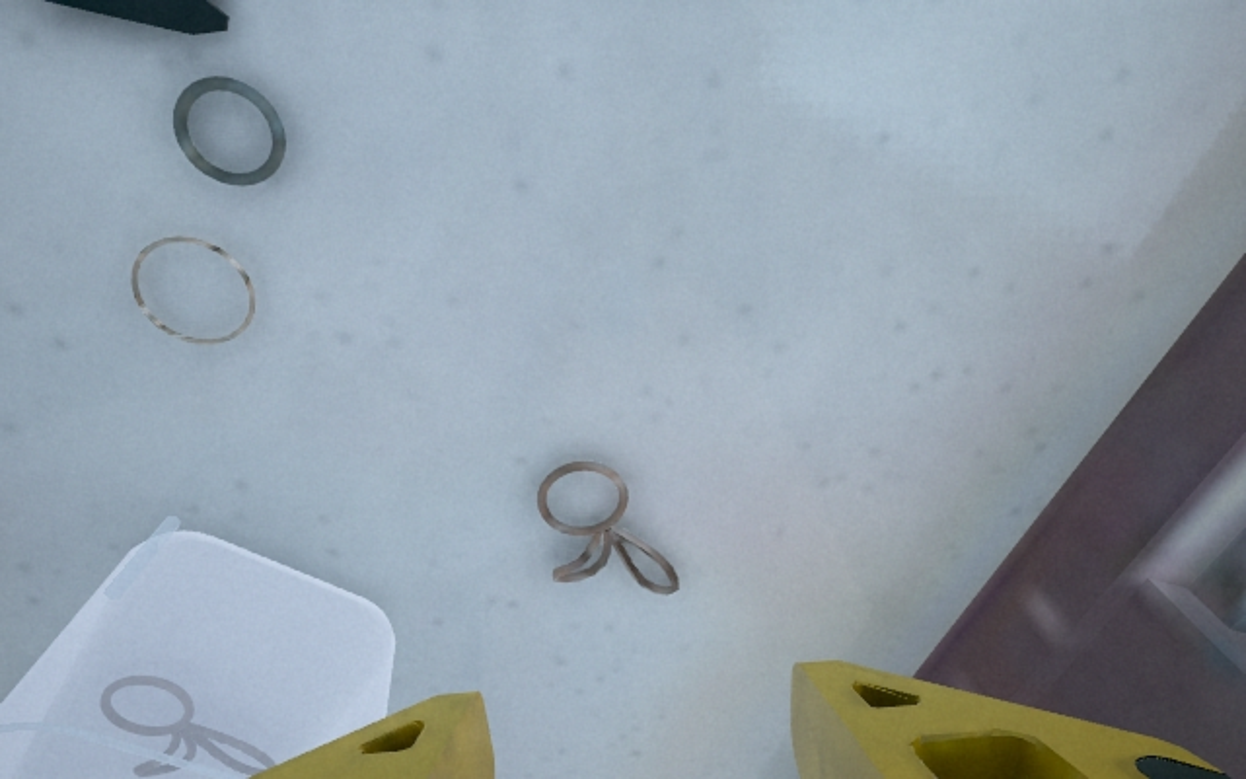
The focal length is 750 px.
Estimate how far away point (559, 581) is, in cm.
17.0
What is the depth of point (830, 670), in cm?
8.3
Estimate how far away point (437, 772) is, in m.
0.070
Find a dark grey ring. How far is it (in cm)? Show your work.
Pixel: (178, 111)
Edge pixels: (194, 166), (264, 96)
Apparent size = sqrt((264 - 194)^2 + (166 - 96)^2) = 99 px
Physical size: about 1.7 cm
Depth = focal length * physical size / apparent size = 750 * 1.7 / 99 = 12.9 cm
